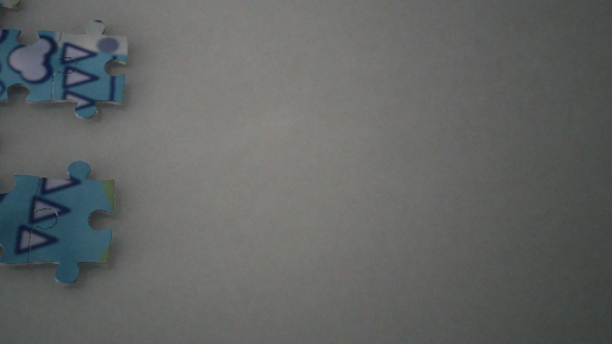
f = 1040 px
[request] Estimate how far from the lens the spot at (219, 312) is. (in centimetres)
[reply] ~19.4 centimetres
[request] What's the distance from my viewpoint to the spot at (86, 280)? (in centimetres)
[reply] ~19.5 centimetres
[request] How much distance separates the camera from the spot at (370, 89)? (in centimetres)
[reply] ~23.2 centimetres
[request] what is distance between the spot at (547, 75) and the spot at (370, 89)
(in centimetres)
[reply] ~4.2 centimetres
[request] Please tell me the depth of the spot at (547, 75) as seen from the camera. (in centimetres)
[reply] ~24.0 centimetres
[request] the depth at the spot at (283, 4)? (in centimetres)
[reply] ~24.5 centimetres
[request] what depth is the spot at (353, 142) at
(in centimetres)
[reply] ~22.2 centimetres
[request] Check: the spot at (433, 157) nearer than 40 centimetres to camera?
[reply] yes
